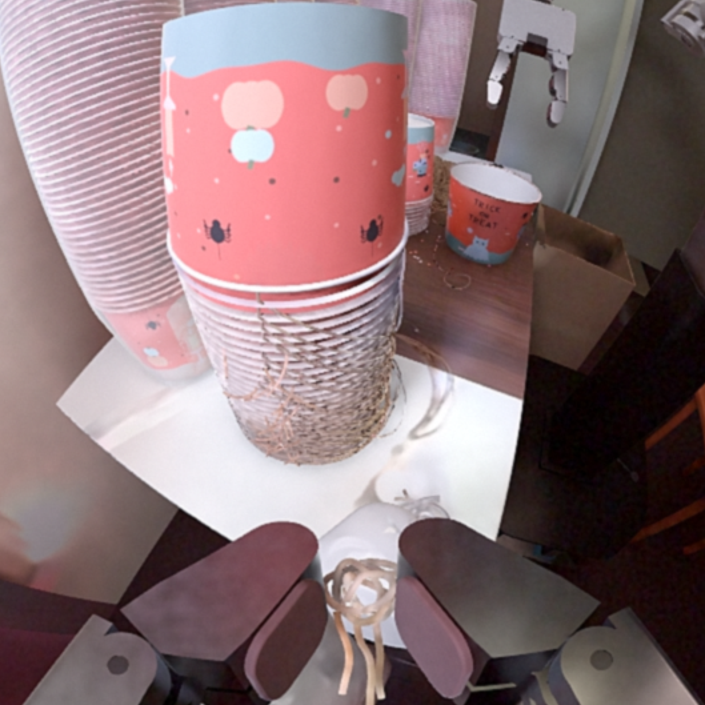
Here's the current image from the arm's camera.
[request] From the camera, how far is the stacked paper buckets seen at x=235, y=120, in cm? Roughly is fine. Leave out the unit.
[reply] 12
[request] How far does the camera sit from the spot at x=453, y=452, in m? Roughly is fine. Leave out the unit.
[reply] 0.37
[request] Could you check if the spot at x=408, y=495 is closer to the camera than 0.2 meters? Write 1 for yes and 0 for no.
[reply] 0
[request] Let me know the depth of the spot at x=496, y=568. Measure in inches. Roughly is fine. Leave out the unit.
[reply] 3
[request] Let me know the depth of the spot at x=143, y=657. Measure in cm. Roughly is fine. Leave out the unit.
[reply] 4
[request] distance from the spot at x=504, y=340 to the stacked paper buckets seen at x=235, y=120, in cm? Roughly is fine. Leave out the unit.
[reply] 45
